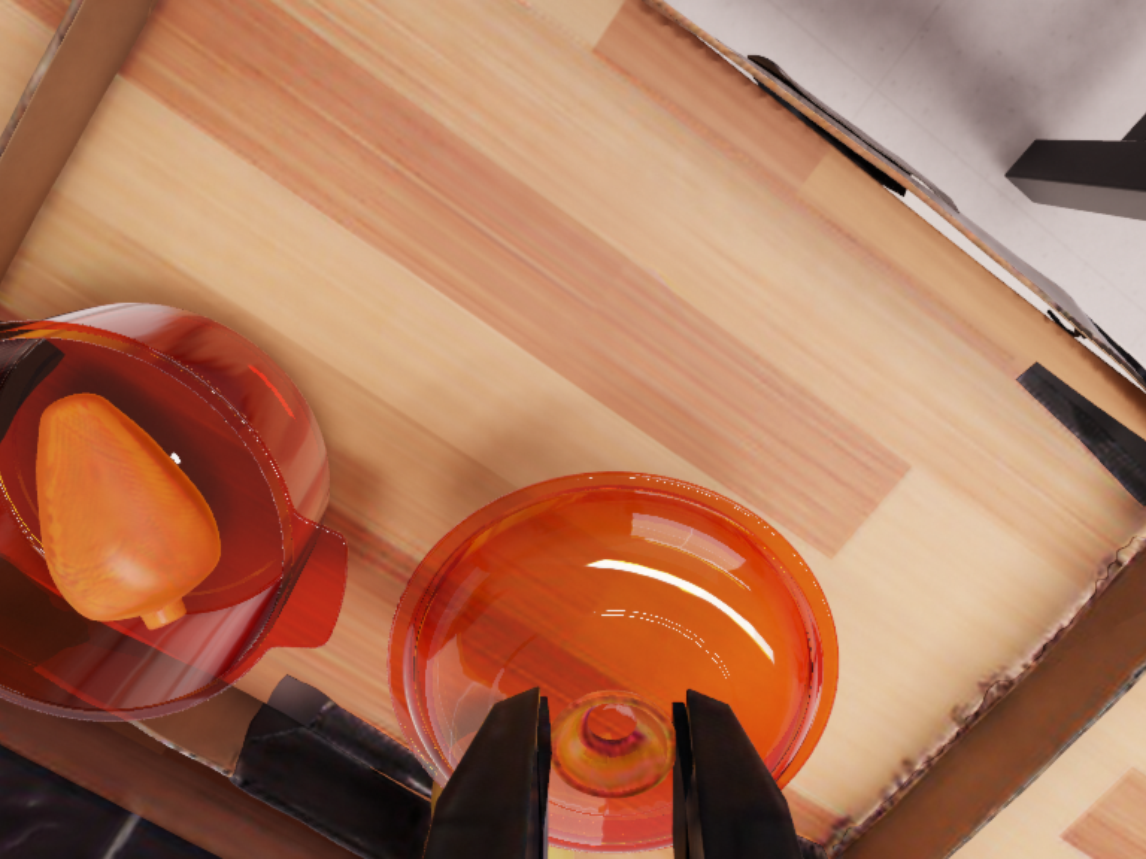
The orange carrot measures 4.2 cm across.
From the viewpoint of this photo, the orange carrot is 18.4 cm away.
